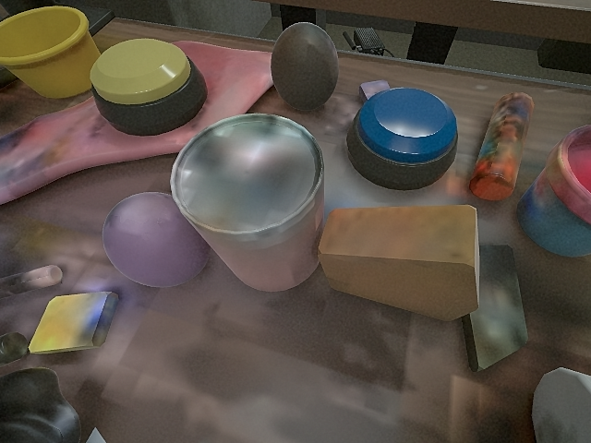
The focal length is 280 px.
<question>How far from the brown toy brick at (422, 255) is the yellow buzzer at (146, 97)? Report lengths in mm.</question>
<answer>206</answer>
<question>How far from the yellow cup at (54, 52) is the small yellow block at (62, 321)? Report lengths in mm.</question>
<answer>222</answer>
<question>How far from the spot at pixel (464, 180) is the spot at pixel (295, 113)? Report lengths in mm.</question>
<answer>151</answer>
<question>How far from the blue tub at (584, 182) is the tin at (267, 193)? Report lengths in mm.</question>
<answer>172</answer>
